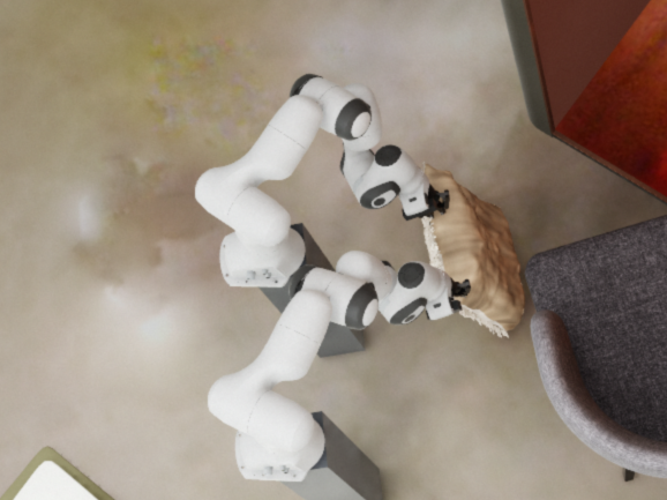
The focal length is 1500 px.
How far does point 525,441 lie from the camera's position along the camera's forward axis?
14.176 feet

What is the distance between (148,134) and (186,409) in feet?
3.078

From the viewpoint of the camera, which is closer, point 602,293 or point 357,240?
point 602,293

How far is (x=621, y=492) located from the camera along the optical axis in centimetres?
421.6

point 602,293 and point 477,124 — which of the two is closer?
point 602,293

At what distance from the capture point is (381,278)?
3.568 meters

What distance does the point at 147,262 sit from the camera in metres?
4.768

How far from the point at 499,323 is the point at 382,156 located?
28.76 inches

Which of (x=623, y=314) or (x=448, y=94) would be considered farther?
(x=448, y=94)

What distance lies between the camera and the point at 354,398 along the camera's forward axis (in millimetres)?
4474

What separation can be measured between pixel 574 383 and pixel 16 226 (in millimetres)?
2123

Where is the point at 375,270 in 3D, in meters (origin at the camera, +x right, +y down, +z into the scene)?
(0.099, 0.049, 3.540)

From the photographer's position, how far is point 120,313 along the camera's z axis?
4.731 m

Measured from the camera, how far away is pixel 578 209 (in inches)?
177.65

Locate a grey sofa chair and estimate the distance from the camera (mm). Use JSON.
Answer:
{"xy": [652, 370], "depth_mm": 3850}

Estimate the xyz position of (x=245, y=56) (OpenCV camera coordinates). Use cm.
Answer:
(-29.0, -63.6, 493.4)

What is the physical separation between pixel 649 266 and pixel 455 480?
0.875 m

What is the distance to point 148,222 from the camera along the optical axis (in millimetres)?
4813
